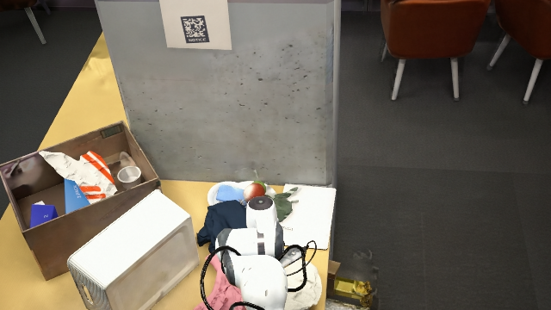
Query: distance from camera to the small round container at (x=126, y=176)?
Result: 2.48 metres
Query: I'd like the distance from the camera to the white box-shaped basket at (x=157, y=263).
Result: 2.08 metres
Query: i need the depth for the chair at (x=403, y=15)
Result: 3.49 metres
Query: Camera-to-surface at (x=327, y=117) range?
Result: 2.28 metres
Query: Less than 1.5 metres between the lens and the white plate at (x=213, y=189)?
Result: nope
Query: Pick the farther one: the surface at (x=463, y=251) or the surface at (x=170, y=145).
Result: the surface at (x=463, y=251)
